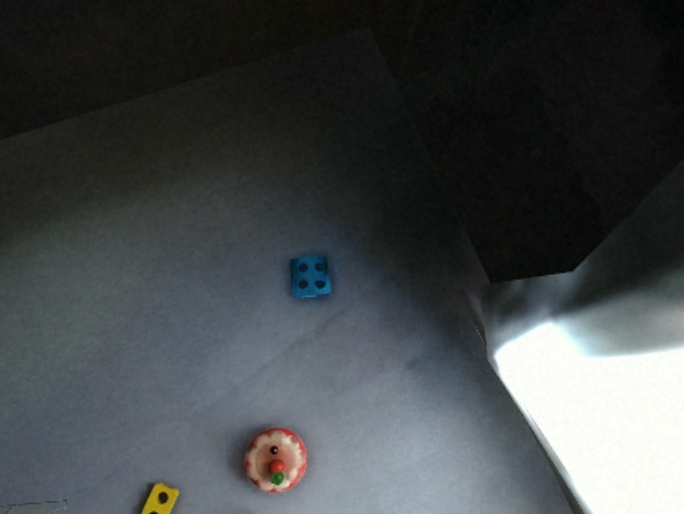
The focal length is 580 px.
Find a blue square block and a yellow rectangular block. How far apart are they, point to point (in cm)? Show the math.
Blue square block: at (315, 275), depth: about 66.9 cm
Yellow rectangular block: at (162, 509), depth: about 59.9 cm
Offset in the image plane: about 28.4 cm
Depth offset = 66.9 - 59.9 = 7.0 cm
Distance = sqrt(offset in the image plane^2 + depth offset^2) = sqrt(28.4^2 + 7.0^2) = 29.2 cm
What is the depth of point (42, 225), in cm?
67.3
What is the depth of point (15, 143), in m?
0.694
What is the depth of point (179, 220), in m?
0.684
